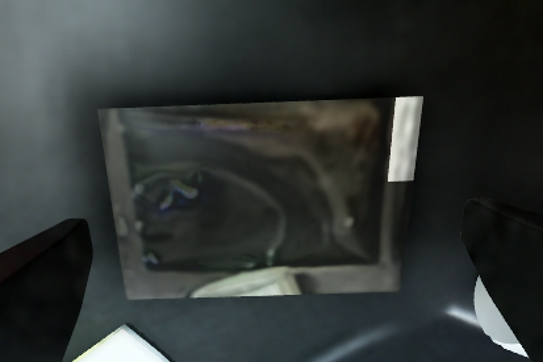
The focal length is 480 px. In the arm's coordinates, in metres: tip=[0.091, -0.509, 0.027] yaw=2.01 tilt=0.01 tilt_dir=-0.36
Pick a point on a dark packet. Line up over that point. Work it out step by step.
Dark packet: pixel (288, 166)
Where the gripper would land: (269, 197)
Gap right in the picture ≈ 0.005 m
Gap up in the picture ≈ 0.009 m
Picture right, in the arm's axes = (cos(yaw), sin(yaw)) = (cos(2.01), sin(2.01)) = (-0.425, 0.905)
Picture up, in the arm's axes = (-sin(yaw), cos(yaw)) = (-0.905, -0.425)
Move = gap right × picture right + gap up × picture up = 0.005 × (-0.425, 0.905) + 0.009 × (-0.905, -0.425) = (-0.010, 0.001) m
New position = tip + move = (0.091, -0.509) + (-0.010, 0.001) = (0.081, -0.508) m
Distance to move = √((-0.010)² + 0.001²) = 0.010 m
Already lined up (within 0.02 m)? 0.010 < 0.02, so yes
